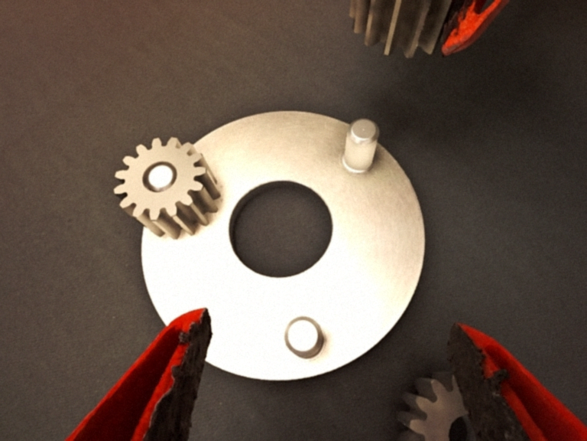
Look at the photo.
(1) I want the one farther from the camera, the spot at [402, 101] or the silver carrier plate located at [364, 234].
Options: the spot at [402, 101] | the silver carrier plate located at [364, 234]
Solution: the spot at [402, 101]
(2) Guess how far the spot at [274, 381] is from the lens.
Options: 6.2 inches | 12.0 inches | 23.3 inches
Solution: 6.2 inches
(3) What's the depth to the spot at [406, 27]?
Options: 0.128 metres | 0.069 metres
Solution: 0.128 metres
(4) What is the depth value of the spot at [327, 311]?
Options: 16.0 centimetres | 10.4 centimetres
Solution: 16.0 centimetres
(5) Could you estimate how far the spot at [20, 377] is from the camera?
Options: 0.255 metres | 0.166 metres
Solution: 0.166 metres
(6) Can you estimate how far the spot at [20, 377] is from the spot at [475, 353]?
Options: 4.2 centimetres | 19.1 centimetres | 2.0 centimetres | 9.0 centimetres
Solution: 19.1 centimetres
